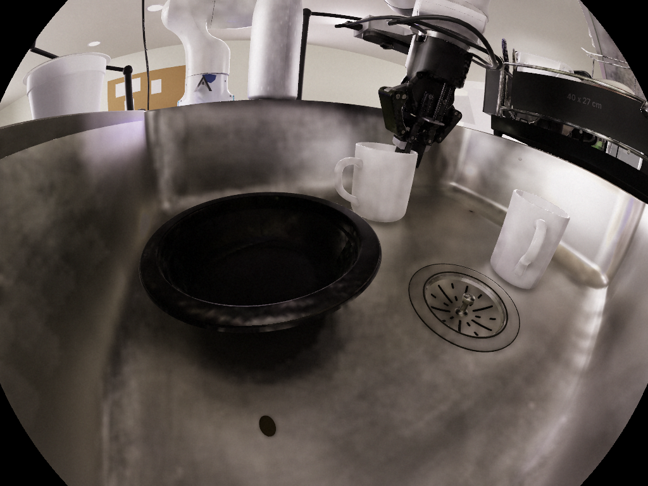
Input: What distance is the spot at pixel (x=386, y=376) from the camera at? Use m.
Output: From where the picture was taken, the spot at pixel (x=386, y=376) is about 0.123 m away.
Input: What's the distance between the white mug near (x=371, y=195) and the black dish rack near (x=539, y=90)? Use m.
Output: The black dish rack near (x=539, y=90) lies at a distance from the white mug near (x=371, y=195) of about 0.408 m.
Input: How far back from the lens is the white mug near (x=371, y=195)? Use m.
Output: The camera sees the white mug near (x=371, y=195) at a depth of 0.278 m.
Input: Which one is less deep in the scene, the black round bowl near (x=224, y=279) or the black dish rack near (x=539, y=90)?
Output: Between the black round bowl near (x=224, y=279) and the black dish rack near (x=539, y=90), the one that comes first in depth is the black round bowl.
